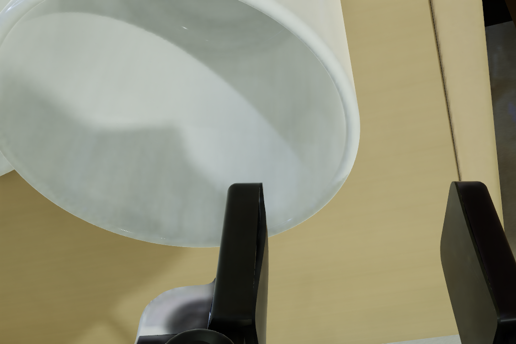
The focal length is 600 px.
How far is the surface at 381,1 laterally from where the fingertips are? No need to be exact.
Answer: 2 cm right
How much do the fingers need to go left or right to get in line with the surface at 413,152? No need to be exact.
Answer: 4 cm right
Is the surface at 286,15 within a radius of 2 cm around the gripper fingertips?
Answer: No
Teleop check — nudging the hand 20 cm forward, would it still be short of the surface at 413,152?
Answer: No
